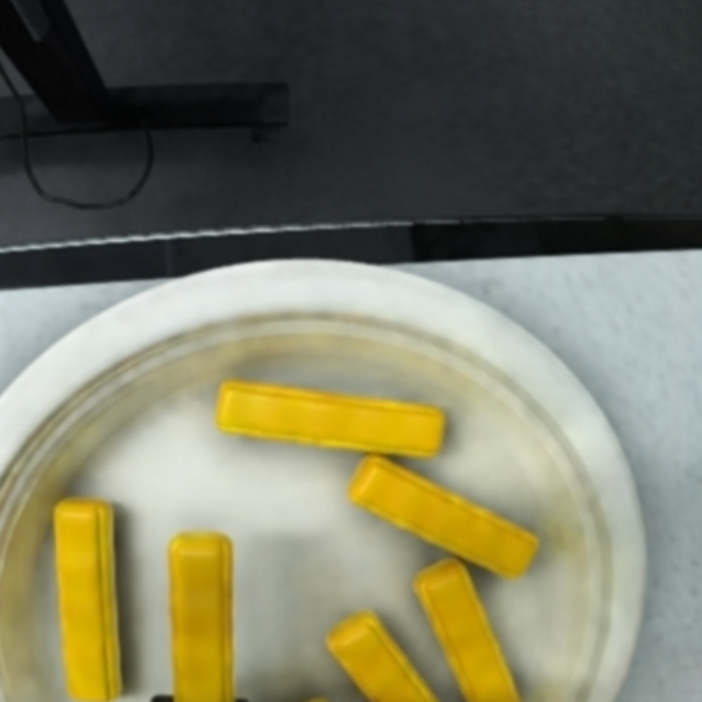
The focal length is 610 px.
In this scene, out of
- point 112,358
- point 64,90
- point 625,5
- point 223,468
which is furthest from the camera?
point 625,5

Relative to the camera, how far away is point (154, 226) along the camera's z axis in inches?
38.67

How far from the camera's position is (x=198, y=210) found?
996mm

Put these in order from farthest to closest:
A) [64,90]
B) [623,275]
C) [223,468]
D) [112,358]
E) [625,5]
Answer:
[625,5] > [64,90] > [623,275] > [223,468] > [112,358]

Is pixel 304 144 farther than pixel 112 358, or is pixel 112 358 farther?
pixel 304 144

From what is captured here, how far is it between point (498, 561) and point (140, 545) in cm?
8.6

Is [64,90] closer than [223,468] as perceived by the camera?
No

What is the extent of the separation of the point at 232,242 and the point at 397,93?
973mm

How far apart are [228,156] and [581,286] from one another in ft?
3.100

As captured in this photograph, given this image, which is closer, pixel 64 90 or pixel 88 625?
pixel 88 625

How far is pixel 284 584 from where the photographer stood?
0.464ft

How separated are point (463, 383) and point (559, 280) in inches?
1.80

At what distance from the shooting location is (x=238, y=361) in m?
0.136

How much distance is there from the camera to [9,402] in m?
0.115

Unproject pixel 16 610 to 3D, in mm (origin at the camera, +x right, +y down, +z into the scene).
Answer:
(-78, 65, 124)

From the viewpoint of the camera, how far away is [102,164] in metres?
0.968

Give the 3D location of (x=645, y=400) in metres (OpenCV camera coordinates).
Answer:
(0.086, 0.015, 0.165)

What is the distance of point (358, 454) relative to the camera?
0.478 feet

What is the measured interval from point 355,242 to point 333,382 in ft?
0.273

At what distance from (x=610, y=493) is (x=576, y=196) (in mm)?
1106

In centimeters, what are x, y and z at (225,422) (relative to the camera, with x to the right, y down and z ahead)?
(-2.7, 1.6, 13.1)

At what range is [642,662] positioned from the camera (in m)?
0.164

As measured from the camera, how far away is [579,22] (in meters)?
1.149
